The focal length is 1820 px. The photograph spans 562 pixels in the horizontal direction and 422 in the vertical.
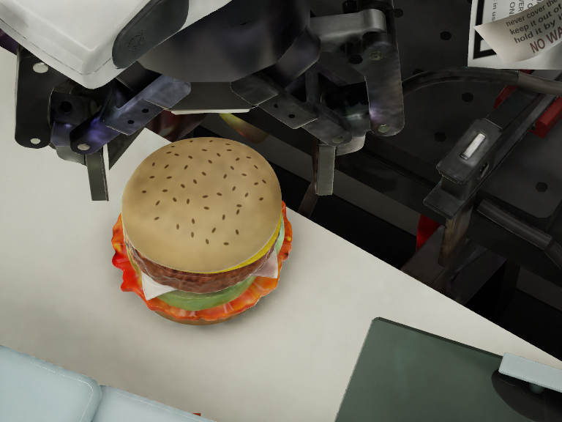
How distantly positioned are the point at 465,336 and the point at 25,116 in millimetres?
226

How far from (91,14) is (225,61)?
3.32 inches

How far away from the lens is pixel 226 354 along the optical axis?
0.793 m

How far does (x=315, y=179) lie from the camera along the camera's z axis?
0.758 metres

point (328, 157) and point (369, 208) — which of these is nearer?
point (328, 157)

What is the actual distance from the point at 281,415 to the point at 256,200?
93 mm

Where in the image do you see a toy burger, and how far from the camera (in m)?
(227, 251), 0.759 m

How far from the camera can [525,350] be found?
797 mm

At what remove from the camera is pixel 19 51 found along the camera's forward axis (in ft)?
2.201

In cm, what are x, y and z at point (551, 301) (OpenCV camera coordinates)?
(25.1, 8.4, 169.6)

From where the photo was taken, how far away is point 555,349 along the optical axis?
1625 mm

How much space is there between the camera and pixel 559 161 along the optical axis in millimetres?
832

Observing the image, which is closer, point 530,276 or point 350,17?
point 350,17

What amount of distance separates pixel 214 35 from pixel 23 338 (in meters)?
0.225

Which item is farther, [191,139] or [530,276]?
[530,276]

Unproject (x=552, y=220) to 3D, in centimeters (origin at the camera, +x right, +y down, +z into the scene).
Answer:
(12.4, 0.4, 82.9)

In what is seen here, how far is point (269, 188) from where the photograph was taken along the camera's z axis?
77.3 centimetres

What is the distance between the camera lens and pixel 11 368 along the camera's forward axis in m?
0.553
